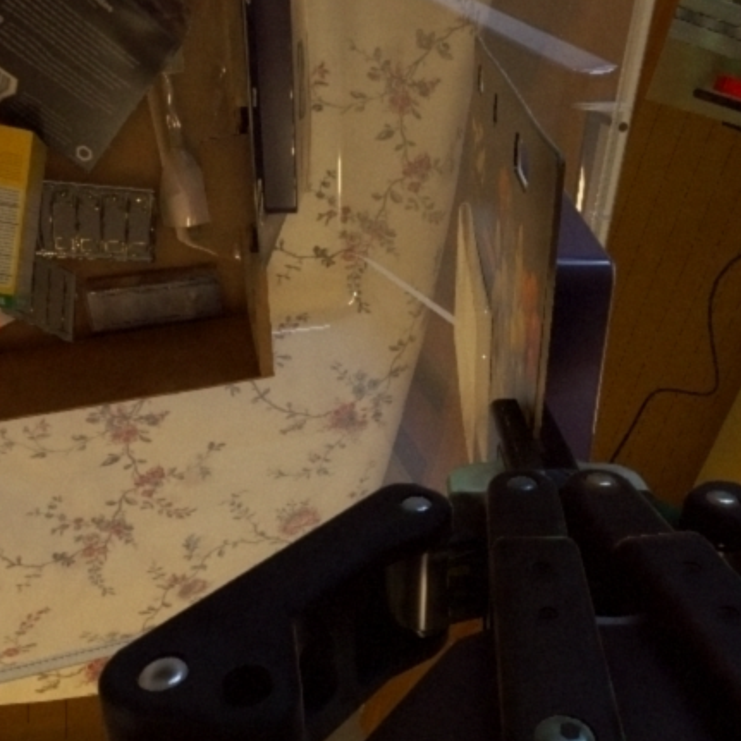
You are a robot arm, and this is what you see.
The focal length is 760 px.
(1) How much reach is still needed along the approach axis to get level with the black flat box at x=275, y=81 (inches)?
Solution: 11.9
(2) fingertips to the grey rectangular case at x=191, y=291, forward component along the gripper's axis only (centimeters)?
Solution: 39.0
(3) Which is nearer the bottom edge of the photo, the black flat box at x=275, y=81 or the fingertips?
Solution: the fingertips
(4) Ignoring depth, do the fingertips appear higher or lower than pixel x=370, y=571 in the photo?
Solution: higher
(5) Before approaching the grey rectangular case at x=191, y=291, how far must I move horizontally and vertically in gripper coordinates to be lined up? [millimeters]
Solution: 167 to the left; 65 down
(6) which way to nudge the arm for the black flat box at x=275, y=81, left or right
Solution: left
